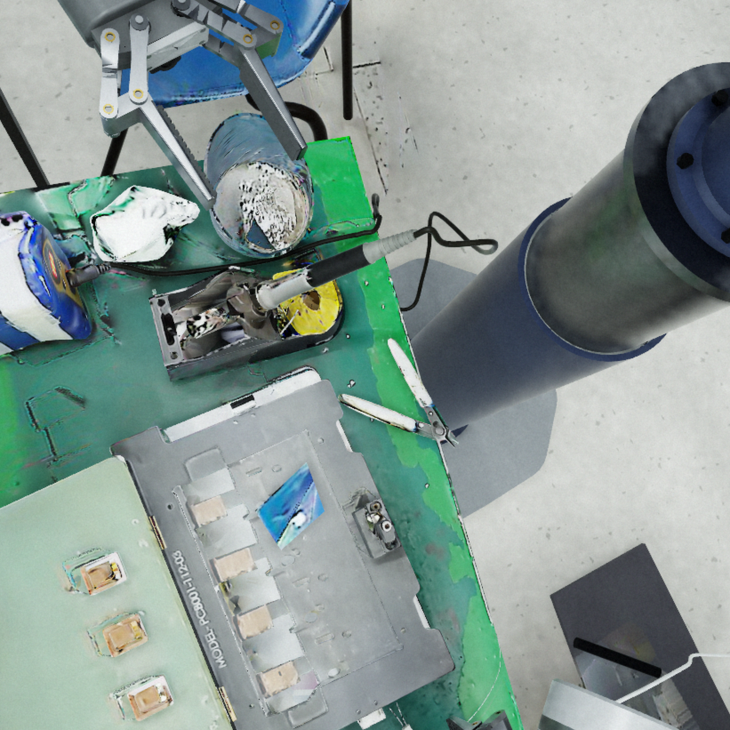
Prompt: Compare the flat rectangular fixture at (127, 595) with the black soldering iron stand at (200, 338): which one is closer to the camera?
Response: It's the flat rectangular fixture.

Prompt: What's the camera depth reading for the white cloth at (124, 238)?
Response: The camera is 70.6 cm from the white cloth at (124, 238).

Prompt: Determine whether the point at (241, 59) is located at a distance greater than 70 cm from the camera.
Response: No

Prompt: What's the range from the camera to the point at (350, 680)?
Response: Somewhere near 59.1 cm.

Prompt: The point at (71, 534) to the black soldering iron stand at (200, 338), how far?
Response: Somewhere around 23.3 cm.

Prompt: If you stretched a string from the point at (268, 179) straight to the flat rectangular fixture at (127, 595), how long would it be?
Response: Around 38.2 cm.

Prompt: depth of the point at (71, 534)
Response: Depth: 55.6 cm.

